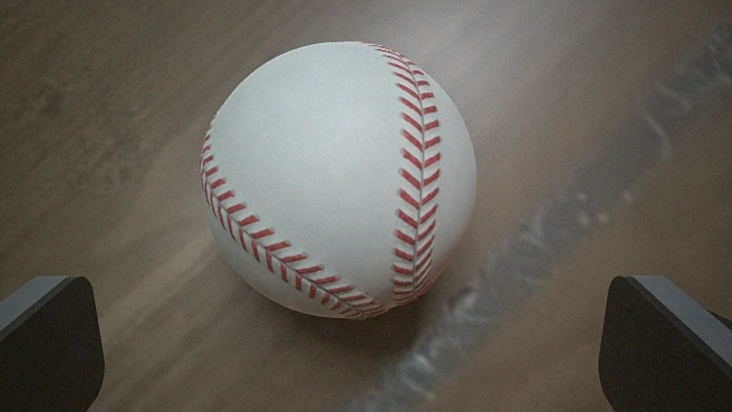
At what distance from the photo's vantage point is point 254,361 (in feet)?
0.59

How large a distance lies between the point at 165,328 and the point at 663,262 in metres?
0.17

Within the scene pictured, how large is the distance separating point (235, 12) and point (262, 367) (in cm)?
12.7

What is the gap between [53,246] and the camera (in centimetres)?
18.9

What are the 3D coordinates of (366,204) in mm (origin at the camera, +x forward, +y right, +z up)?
(119, 0, 0)

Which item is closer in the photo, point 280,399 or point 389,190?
point 389,190

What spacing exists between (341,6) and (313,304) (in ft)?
0.40

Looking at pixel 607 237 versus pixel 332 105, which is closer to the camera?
pixel 332 105

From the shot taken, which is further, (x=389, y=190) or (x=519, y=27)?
(x=519, y=27)

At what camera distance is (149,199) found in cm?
19.2

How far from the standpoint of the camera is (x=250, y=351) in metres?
0.18

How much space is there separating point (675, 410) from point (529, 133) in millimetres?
135

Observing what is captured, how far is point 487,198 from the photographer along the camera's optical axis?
0.627 ft

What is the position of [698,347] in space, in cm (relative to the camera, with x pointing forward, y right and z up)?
(6.8, 4.0, -1.7)

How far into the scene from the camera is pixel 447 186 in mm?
128

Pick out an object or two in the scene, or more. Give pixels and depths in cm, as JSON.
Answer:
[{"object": "white baseball", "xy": [353, 157], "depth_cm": 11.8}]

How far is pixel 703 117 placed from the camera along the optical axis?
197mm

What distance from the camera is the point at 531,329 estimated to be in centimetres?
18.2
